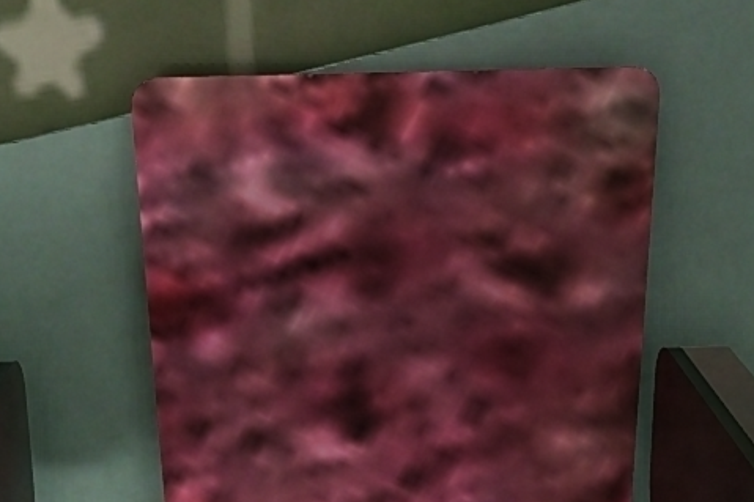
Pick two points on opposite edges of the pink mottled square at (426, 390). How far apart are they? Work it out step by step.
True span ≈ 5.7 cm
Opposite edges: (155, 390), (639, 390)
Apparent span = 639 - 155 = 484 px
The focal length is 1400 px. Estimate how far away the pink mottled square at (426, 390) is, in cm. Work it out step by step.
Distance from the camera = focal length * true span / apparent span = 1400 * 5.7 / 484 = 16.5 cm
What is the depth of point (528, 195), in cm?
15.9
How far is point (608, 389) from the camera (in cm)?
16.6
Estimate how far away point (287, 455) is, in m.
0.17
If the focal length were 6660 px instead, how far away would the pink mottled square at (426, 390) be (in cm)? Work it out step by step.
Distance from the camera = focal length * true span / apparent span = 6660 * 5.7 / 484 = 78.4 cm
